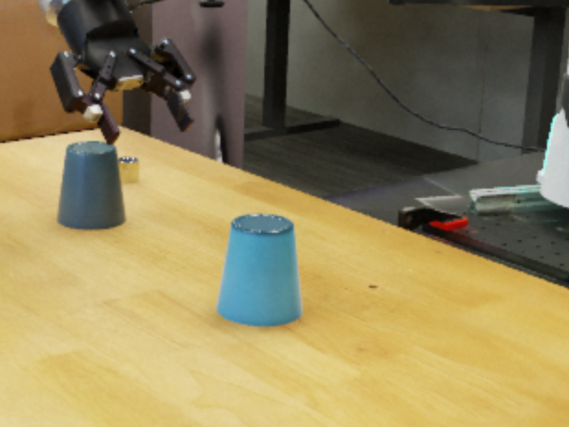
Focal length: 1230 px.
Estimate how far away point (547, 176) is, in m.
1.407
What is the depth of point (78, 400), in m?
0.938
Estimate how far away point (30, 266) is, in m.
1.223
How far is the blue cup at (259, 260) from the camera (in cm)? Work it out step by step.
True size ≈ 10.3 cm
Edge pixels: (259, 212), (259, 325)
Size in the image = 325 − 212 = 113 px
Distance from the camera = focal length × true size ÷ size in the image = 1230 × 10.3 ÷ 113 = 112.1 cm
